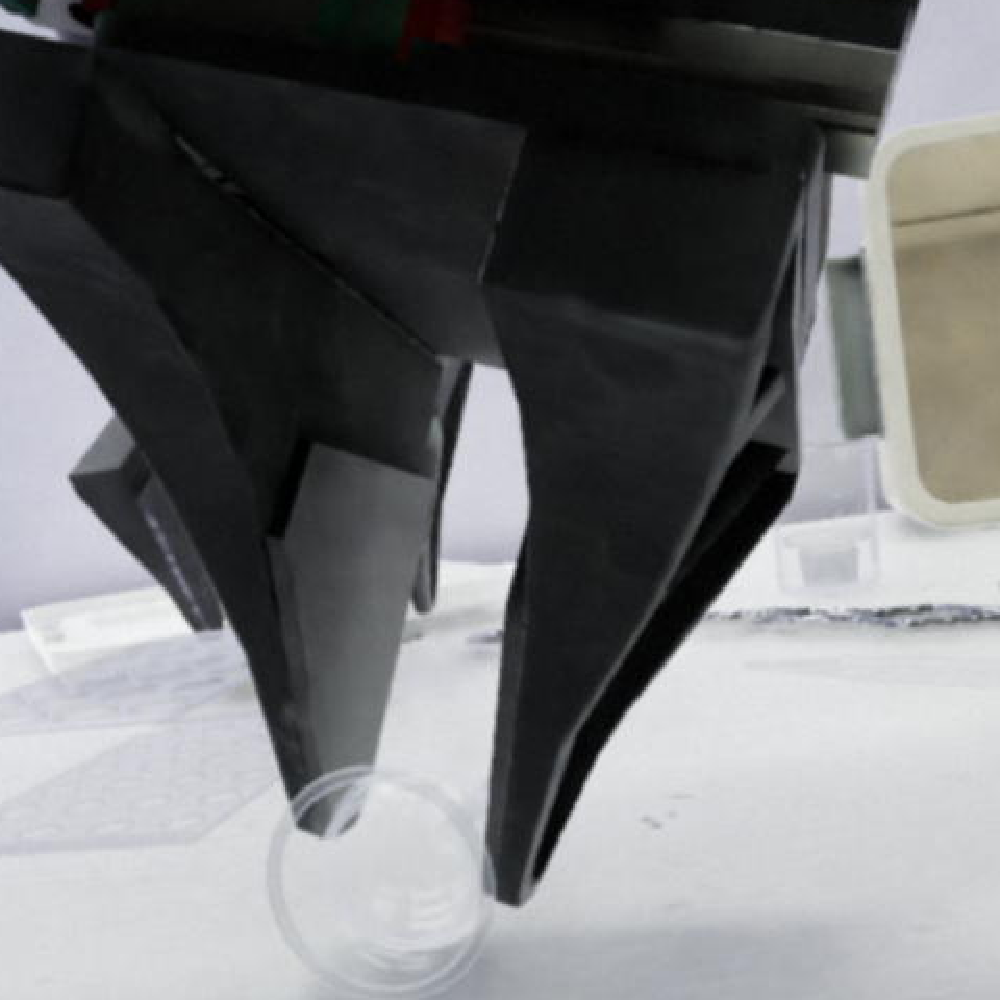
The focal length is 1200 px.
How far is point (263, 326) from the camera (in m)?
0.135
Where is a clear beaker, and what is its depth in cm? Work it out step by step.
Location: (842, 501)
Endpoints: (825, 441), (827, 595)
Size in pixels = √((827 - 825)² + (595 - 441)²) = 154 px
Real size ≈ 6.2 cm
Distance from the camera = focal length · real size / size in pixels = 1200 · 6.2 / 154 = 48.3 cm
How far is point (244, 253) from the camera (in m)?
0.127
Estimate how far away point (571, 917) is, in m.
0.198
